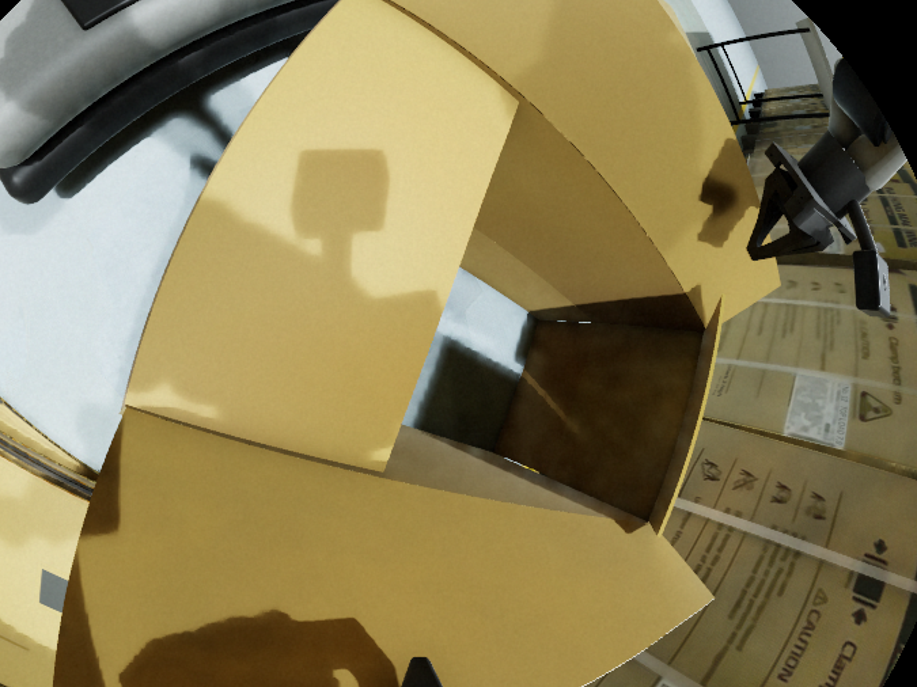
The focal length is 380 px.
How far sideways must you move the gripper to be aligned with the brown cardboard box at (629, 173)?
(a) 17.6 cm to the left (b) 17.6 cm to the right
(b) 17.6 cm to the right
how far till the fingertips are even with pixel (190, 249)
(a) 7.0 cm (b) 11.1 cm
(a) 7.0 cm
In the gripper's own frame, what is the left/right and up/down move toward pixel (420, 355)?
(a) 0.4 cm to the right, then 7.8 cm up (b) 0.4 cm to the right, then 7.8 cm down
(a) 0.4 cm to the right, then 7.8 cm up
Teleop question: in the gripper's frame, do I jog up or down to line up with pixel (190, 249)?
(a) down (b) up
(b) up
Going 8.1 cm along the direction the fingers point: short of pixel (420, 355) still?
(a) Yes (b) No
(a) Yes
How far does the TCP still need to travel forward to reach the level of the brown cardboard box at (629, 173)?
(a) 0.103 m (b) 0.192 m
(b) 0.192 m
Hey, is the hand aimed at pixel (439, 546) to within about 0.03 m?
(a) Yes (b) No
(a) Yes
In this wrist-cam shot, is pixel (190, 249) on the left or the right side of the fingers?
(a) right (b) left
(b) left
